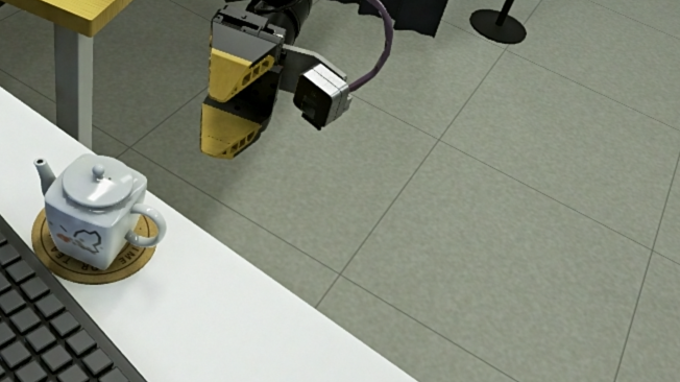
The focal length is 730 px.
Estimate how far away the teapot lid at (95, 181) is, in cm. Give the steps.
Physical size ≈ 5.1 cm
Edges: (61, 181), (133, 181)
Size in pixels = 133 - 61 = 72 px
Distance from the camera = focal length × physical size / size in pixels = 730 × 5.1 / 72 = 51.7 cm
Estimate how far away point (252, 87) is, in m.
0.685
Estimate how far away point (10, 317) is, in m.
0.508
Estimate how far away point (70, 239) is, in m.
0.544
